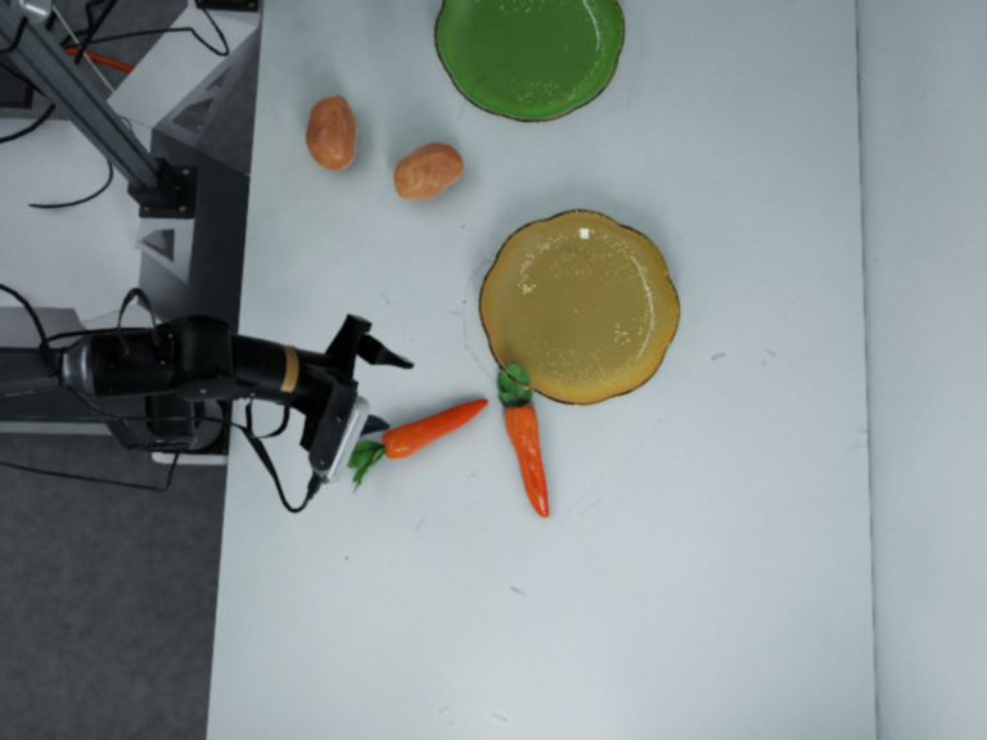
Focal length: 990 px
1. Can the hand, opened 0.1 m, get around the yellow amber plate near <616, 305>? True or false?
False
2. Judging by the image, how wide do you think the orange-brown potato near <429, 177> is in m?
0.06
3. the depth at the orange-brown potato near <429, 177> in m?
1.23
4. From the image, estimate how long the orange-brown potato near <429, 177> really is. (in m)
0.09
